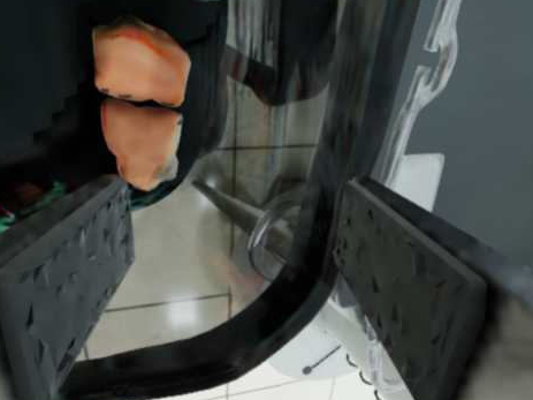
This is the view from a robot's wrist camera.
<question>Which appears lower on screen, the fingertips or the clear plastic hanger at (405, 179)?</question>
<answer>the fingertips</answer>
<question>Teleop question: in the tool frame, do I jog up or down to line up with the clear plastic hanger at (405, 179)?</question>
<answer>down</answer>
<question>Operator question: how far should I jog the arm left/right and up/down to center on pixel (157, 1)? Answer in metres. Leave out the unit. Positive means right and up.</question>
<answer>(-0.062, 0.094)</answer>
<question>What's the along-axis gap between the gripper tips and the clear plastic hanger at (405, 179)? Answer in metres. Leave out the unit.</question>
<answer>0.186</answer>
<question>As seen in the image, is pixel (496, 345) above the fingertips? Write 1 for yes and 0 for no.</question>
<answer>0</answer>
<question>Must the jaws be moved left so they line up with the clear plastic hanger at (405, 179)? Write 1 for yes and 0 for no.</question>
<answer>0</answer>
